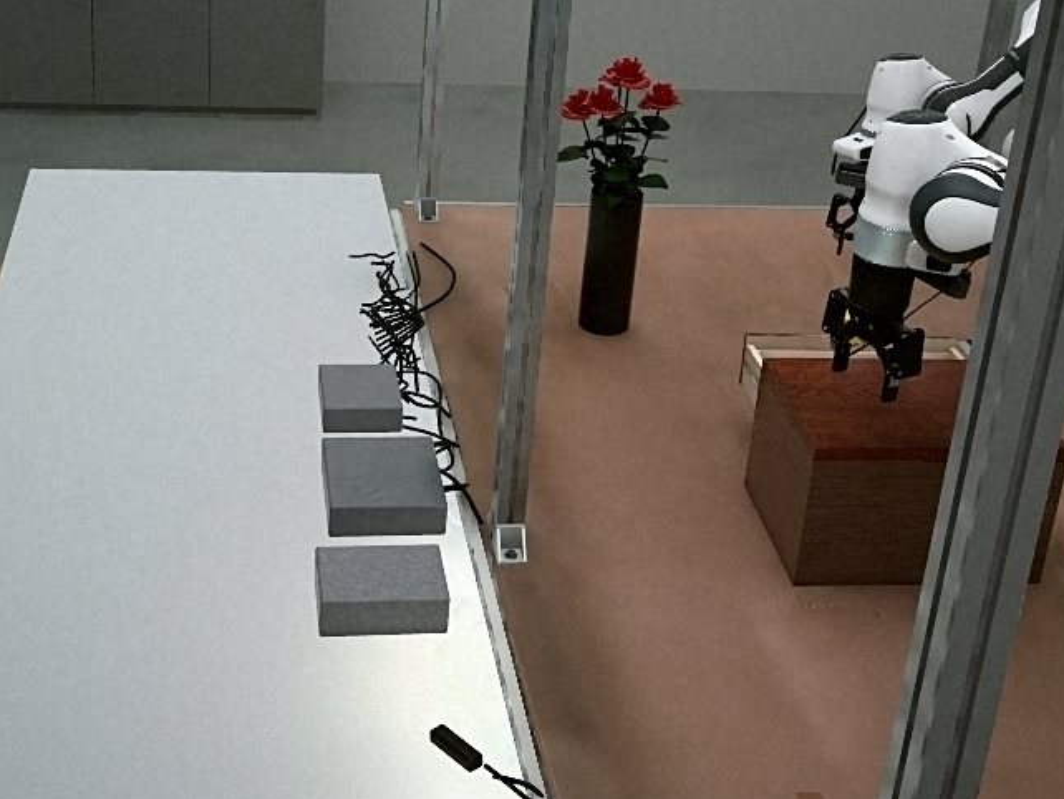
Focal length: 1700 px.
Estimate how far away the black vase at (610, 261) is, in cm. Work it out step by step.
Real span ≈ 8.9 cm
Opposite edges: (583, 258), (636, 264)
Span in pixels = sqrt((636 - 583)^2 + (264 - 258)^2) = 53 px
Depth = focal length * real span / span in pixels = 1700 * 8.9 / 53 = 285.5 cm
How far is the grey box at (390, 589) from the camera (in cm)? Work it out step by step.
Real span ≈ 16.5 cm
Opposite edges: (315, 591), (449, 588)
Span in pixels = sqrt((449 - 315)^2 + (591 - 588)^2) = 134 px
Depth = focal length * real span / span in pixels = 1700 * 16.5 / 134 = 209.3 cm
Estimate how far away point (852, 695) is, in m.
2.044
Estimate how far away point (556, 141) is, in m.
2.055
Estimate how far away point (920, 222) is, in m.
1.875
